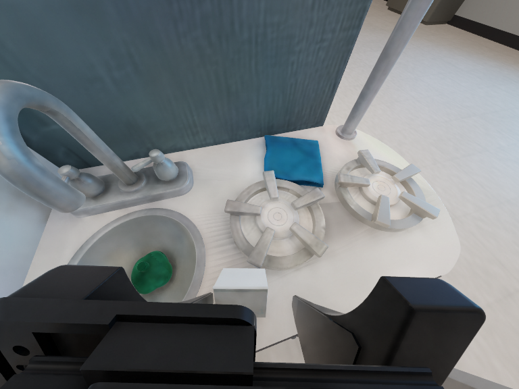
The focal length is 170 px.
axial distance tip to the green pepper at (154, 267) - 73 mm
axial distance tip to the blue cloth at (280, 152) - 195 mm
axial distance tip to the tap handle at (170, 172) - 124 mm
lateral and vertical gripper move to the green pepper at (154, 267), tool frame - 136 mm to the left and 34 mm down
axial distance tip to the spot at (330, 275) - 52 mm
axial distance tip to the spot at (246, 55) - 159 mm
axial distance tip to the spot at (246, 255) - 58 mm
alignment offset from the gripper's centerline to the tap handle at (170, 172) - 119 mm to the left and 85 mm up
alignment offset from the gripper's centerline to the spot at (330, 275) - 91 mm to the right and 26 mm down
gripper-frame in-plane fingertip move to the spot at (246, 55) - 11 mm to the left and 234 mm up
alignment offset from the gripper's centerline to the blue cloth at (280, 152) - 43 mm to the right and 106 mm up
